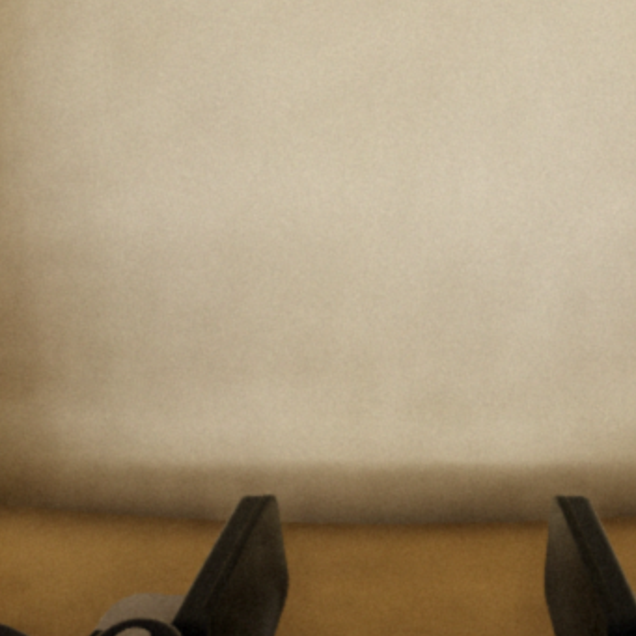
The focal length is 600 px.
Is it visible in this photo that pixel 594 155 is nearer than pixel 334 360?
Yes

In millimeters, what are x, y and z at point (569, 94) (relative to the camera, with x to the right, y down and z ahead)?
(58, -56, 128)

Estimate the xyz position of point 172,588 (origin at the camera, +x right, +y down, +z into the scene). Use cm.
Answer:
(-3.8, 6.5, 13.5)

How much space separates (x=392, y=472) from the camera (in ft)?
0.51

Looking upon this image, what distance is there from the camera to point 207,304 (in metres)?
0.15

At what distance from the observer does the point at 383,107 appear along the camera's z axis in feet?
0.45

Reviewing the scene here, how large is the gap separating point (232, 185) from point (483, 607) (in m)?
0.12

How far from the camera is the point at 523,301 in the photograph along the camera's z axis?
5.52 inches

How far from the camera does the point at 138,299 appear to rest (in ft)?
0.51

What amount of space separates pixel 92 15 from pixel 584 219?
0.14m

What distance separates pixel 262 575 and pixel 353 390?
0.225ft

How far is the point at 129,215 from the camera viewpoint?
6.00 inches

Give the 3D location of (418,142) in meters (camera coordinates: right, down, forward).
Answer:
(0.023, -0.042, 0.137)

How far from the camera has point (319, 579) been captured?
0.445 ft

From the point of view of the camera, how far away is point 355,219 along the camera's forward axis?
0.470ft

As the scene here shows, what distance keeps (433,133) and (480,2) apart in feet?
0.12

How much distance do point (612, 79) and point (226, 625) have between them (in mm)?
140

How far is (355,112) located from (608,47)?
64mm

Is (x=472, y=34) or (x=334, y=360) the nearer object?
(x=472, y=34)

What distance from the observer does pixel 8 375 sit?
0.556 ft
